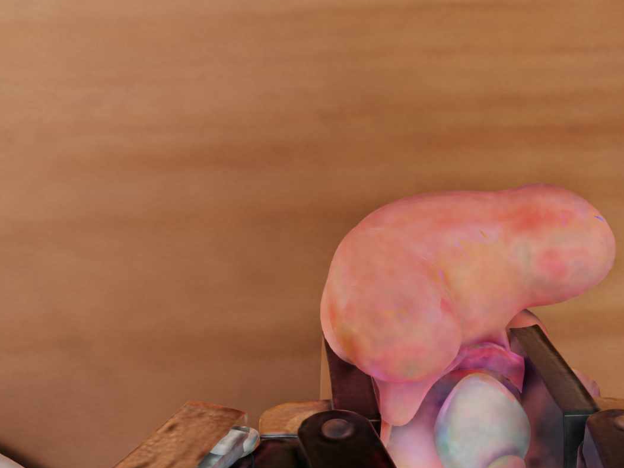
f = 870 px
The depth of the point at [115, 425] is 22.9cm.
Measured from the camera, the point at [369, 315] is 12.7cm away.
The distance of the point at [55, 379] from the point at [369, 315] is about 12.5cm.
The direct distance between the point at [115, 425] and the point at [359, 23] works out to 12.1cm.
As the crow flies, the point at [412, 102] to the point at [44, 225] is 9.4cm.
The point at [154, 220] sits 21.2cm from the camera.
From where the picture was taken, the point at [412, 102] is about 20.5cm away.
